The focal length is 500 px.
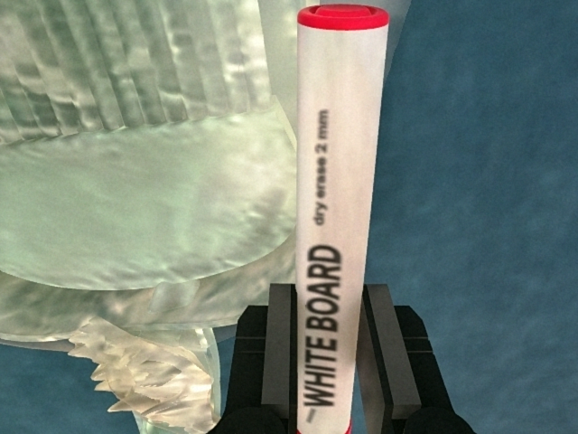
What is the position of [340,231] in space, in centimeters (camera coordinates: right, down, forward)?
(1.0, 0.3, 10.2)

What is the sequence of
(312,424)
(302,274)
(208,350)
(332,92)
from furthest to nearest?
1. (208,350)
2. (312,424)
3. (302,274)
4. (332,92)

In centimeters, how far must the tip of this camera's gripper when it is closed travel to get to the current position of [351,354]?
0.9

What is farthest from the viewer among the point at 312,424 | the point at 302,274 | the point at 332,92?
the point at 312,424

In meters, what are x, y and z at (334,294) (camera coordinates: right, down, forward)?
(0.010, 0.017, 0.111)

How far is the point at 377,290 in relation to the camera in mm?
118

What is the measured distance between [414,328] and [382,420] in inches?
1.01

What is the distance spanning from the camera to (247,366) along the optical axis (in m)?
0.104

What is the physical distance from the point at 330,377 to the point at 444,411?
40 millimetres

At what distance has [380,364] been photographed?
0.099 meters

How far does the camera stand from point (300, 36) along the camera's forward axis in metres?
0.087

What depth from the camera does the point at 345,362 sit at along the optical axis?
0.405 ft

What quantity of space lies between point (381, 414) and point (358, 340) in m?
0.030

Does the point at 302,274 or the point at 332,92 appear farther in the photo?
the point at 302,274

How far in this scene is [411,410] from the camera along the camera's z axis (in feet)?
0.302

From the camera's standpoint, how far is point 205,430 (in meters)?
0.185

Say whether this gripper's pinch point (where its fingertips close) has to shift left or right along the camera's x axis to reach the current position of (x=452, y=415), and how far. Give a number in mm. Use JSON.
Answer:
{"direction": "right", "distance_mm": 19}

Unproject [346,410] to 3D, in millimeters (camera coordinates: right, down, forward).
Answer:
(15, 52, 135)

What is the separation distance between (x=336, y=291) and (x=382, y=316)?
12 mm

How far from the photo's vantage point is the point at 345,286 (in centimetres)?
11.0

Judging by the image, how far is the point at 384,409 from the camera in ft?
0.301

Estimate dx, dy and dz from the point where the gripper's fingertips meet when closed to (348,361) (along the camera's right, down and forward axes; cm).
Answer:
(0.5, 0.8, 0.2)

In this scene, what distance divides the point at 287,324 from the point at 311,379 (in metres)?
0.025

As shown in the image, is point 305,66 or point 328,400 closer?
point 305,66

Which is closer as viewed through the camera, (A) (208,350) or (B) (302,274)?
(B) (302,274)

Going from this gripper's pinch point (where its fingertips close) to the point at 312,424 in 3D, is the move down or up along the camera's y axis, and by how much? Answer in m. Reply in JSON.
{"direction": "down", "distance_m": 0.028}

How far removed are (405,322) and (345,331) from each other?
1.4 cm
